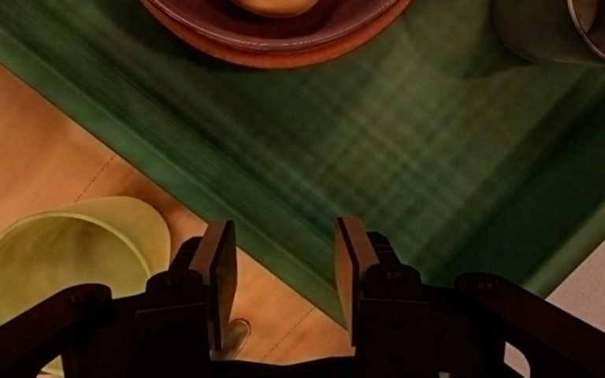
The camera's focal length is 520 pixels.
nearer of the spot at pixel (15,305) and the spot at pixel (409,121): spot at pixel (15,305)
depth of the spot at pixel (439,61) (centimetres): 28.7
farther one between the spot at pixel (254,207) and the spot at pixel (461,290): spot at pixel (254,207)
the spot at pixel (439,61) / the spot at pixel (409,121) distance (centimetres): 3.7
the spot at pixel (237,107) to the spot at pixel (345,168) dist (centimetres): 7.1
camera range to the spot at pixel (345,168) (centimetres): 30.0
